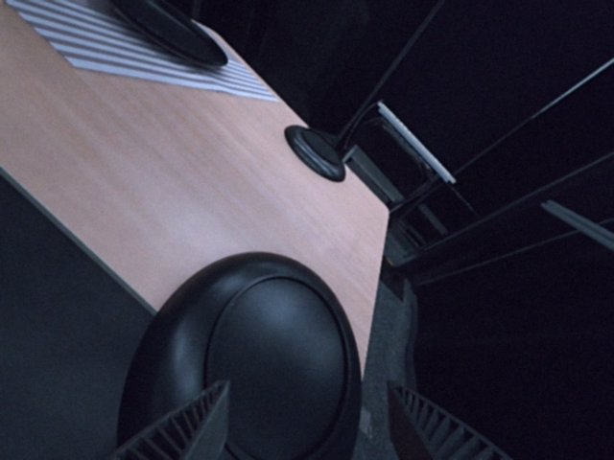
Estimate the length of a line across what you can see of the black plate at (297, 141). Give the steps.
Actual span ≈ 19.8 cm
Opposite edges: (289, 125), (344, 180)
Span in pixels = √((344 - 289)² + (180 - 125)²) = 78 px
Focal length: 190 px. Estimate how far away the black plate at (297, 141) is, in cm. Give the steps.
Distance from the camera = focal length · actual span / span in pixels = 190 · 19.8 / 78 = 48.2 cm
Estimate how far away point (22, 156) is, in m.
0.146
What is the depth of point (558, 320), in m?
0.686
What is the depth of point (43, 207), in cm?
13.9
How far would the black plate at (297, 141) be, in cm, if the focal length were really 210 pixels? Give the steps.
Distance from the camera = focal length · actual span / span in pixels = 210 · 19.8 / 78 = 53.3 cm
